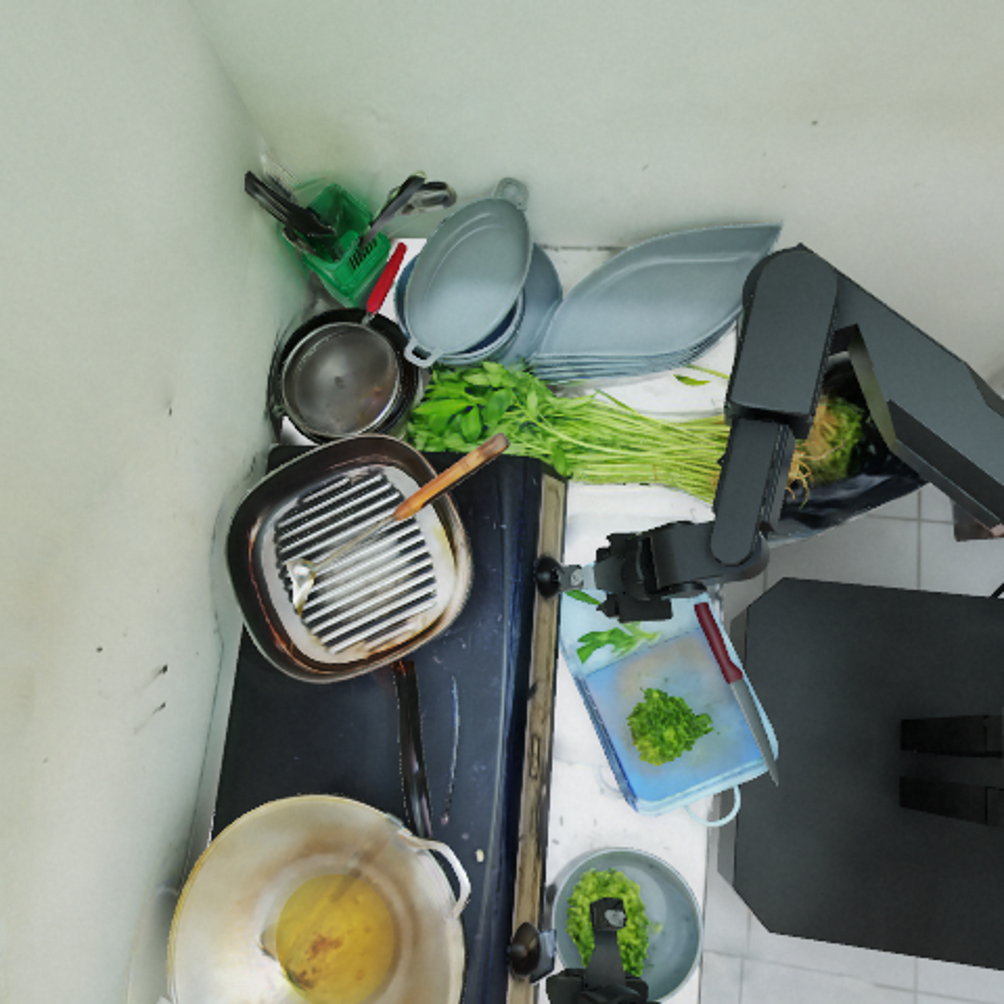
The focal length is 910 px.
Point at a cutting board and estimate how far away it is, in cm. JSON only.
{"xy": [605, 687], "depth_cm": 110.0}
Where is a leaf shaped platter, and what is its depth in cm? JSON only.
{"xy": [618, 298], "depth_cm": 118.2}
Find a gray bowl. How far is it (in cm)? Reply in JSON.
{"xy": [676, 917], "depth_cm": 104.0}
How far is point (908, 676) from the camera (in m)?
1.594
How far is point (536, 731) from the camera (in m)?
1.054
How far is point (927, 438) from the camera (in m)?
0.868
